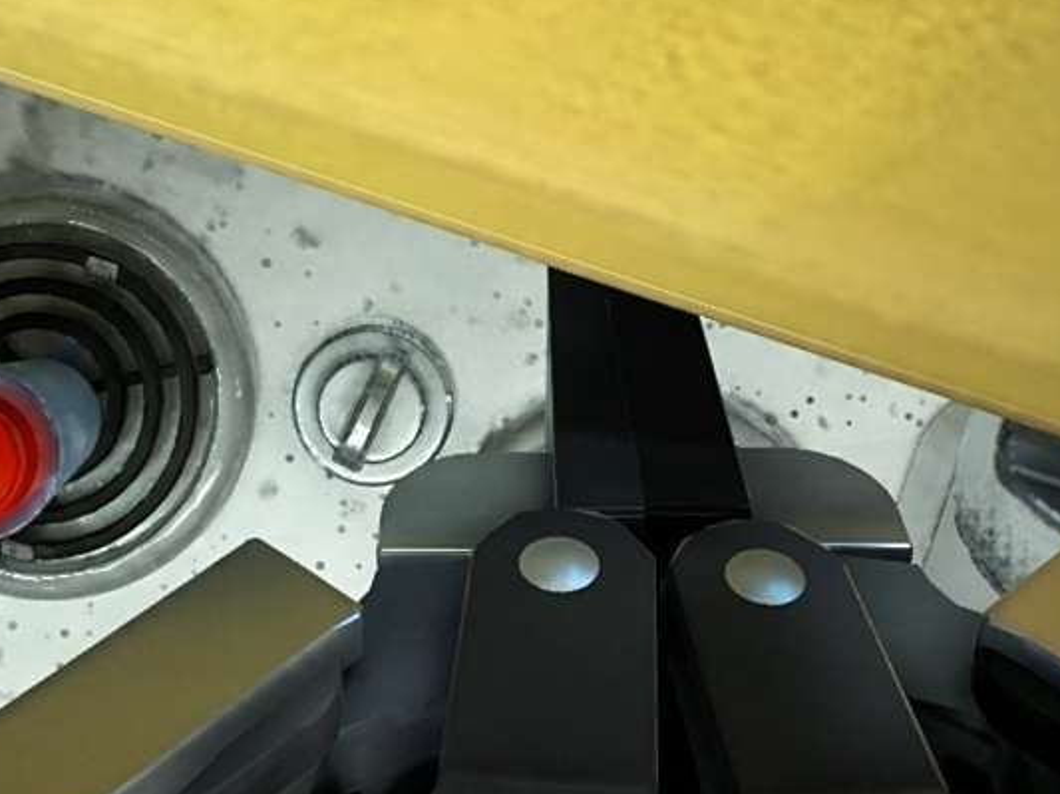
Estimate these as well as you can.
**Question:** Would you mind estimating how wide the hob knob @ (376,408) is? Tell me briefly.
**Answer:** To fit around the hob knob @ (376,408), the fingers should spread 3.5 centimetres.

